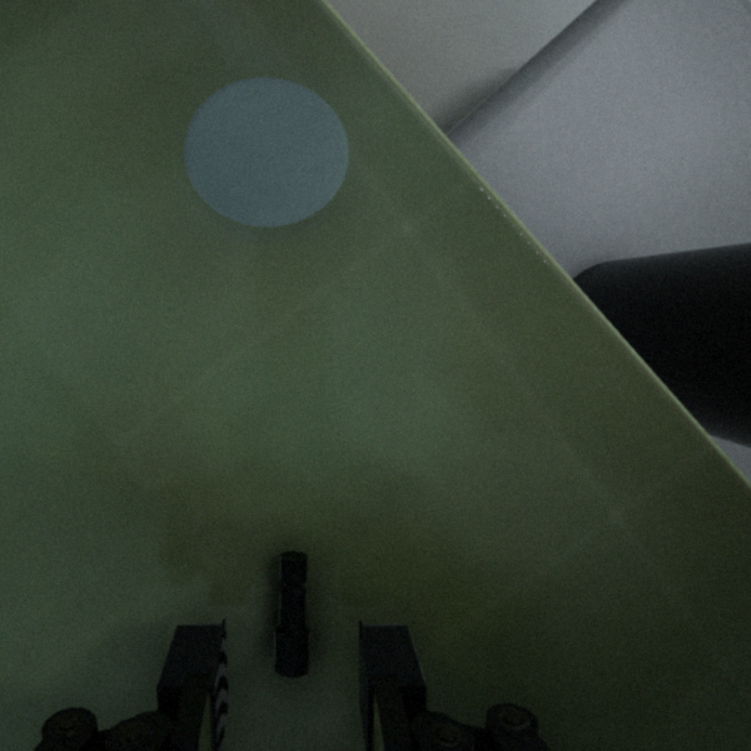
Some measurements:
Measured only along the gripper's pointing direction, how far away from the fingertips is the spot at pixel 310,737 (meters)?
Along where the gripper points, the separation between its tips and the spot at pixel 310,737 is 0.015 meters.
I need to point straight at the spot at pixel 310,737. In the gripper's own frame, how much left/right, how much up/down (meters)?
The alignment correction needed for the spot at pixel 310,737 in the gripper's frame is 0.003 meters to the right and 0.031 meters down.
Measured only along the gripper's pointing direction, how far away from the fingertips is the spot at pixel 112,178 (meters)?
Along where the gripper points, the separation between its tips and the spot at pixel 112,178 is 0.030 meters.
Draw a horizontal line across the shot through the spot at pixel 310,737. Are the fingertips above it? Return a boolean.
True.
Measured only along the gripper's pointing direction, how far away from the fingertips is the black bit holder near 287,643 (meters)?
Along where the gripper points, the separation between its tips and the black bit holder near 287,643 is 0.011 meters.
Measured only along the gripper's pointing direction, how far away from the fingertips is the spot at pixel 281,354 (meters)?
Along where the gripper points, the separation between its tips and the spot at pixel 281,354 is 0.026 meters.
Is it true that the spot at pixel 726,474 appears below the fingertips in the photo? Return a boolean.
False.
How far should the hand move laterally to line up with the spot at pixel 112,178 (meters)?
Seen from the wrist camera, the spot at pixel 112,178 is offset from the fingertips by 0.037 meters to the left.
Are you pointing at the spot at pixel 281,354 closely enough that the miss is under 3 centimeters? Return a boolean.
False
